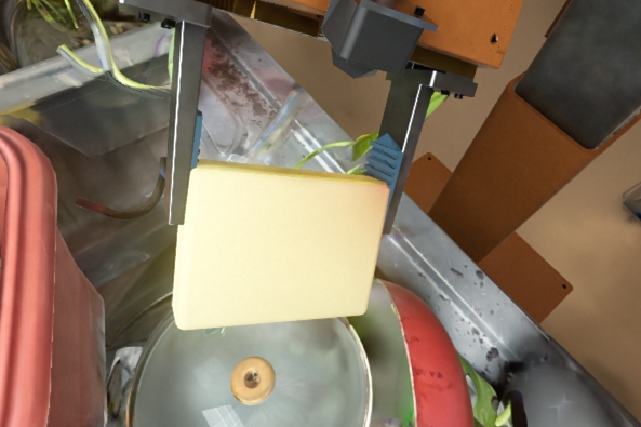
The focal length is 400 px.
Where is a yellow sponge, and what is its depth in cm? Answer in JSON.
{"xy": [310, 253], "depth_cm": 17.9}
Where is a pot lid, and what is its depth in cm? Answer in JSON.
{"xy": [223, 408], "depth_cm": 34.4}
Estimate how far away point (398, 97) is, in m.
0.189
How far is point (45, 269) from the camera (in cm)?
21.4
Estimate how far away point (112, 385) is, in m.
0.424
